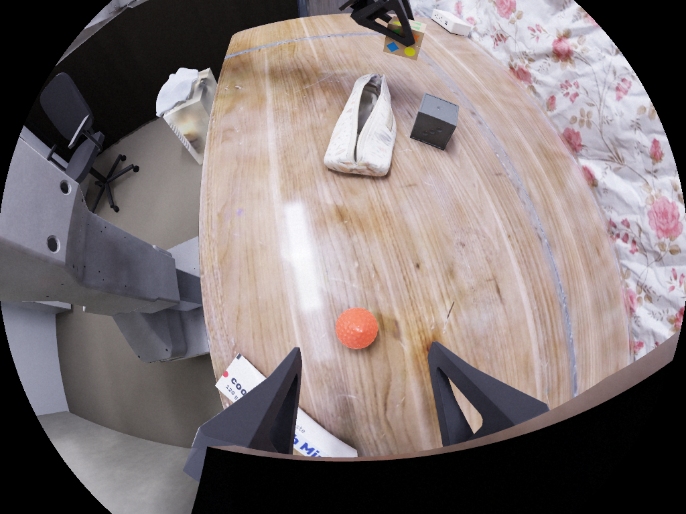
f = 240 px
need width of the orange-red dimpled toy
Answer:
1.5 inches
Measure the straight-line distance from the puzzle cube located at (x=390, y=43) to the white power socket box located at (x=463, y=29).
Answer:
21.8 inches
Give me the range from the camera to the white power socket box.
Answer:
16.9 inches
